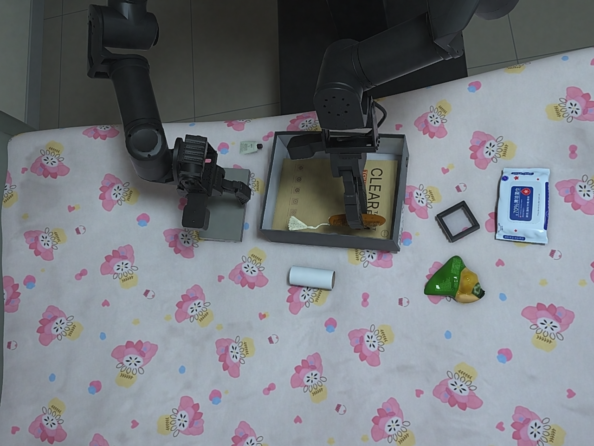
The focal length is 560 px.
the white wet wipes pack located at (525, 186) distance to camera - 1.2 m
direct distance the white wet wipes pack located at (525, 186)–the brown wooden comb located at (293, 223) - 0.5 m
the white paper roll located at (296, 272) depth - 1.3 m
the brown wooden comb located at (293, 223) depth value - 1.2 m
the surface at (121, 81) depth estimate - 1.1 m
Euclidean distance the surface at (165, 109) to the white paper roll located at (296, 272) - 1.2 m
